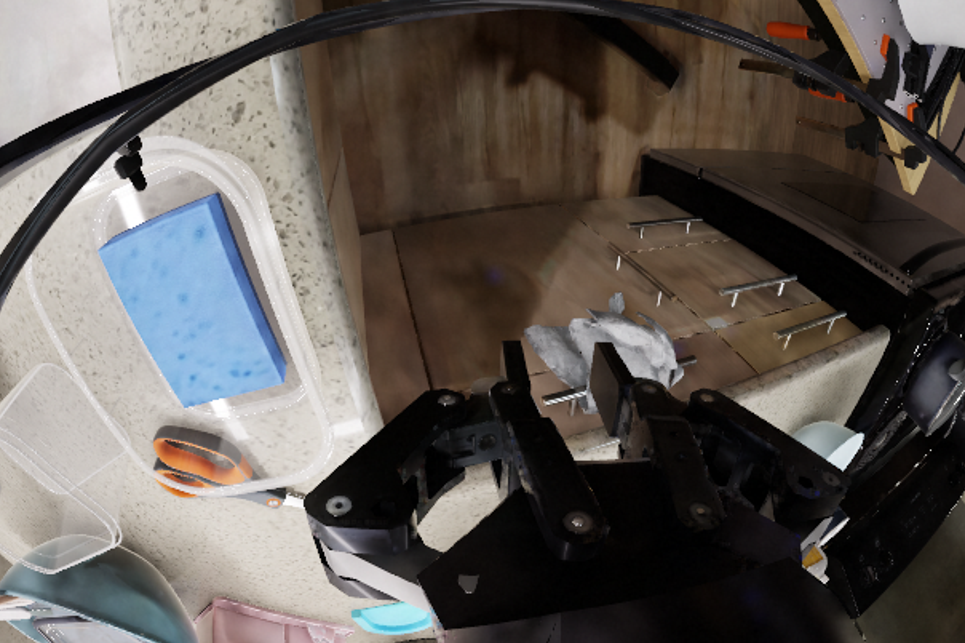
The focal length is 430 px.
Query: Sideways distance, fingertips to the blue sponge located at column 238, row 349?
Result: 160 millimeters to the left
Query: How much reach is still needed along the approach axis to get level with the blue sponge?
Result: 34 millimeters
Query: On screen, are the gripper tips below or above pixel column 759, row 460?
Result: above
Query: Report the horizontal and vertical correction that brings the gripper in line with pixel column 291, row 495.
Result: 182 millimeters to the left; 158 millimeters down
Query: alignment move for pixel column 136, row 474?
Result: 312 millimeters to the left; 125 millimeters down
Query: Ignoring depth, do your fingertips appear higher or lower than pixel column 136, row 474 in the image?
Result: higher
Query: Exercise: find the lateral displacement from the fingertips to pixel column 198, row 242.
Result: 163 millimeters to the left
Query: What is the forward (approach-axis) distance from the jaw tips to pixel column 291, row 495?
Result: 79 millimeters
